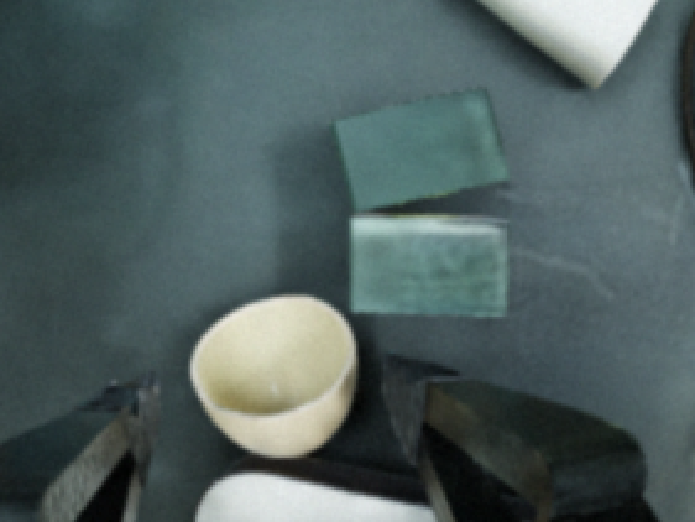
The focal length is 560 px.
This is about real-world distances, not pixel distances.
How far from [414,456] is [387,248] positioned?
5.0 centimetres

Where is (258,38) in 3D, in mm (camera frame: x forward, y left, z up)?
(158, 24, 67)

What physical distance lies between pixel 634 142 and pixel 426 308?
3.58 inches

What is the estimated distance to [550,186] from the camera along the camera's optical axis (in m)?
0.16

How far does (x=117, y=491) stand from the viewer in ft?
0.35

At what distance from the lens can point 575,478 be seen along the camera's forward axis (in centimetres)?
7.6

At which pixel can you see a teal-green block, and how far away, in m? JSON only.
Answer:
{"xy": [389, 278], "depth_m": 0.126}

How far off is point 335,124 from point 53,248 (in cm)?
10.9

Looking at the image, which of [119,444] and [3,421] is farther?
[3,421]

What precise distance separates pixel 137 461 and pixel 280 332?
6.2 centimetres

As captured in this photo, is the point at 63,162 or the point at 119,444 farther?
the point at 63,162

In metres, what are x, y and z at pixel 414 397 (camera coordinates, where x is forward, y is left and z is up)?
(0.126, -0.016, -0.031)

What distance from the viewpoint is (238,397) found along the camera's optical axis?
0.524 feet

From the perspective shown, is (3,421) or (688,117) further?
(3,421)

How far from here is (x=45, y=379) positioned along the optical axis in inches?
6.87

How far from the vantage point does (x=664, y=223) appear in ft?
0.52

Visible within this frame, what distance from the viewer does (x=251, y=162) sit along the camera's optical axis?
0.16 metres

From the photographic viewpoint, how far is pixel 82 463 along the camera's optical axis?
0.08 m
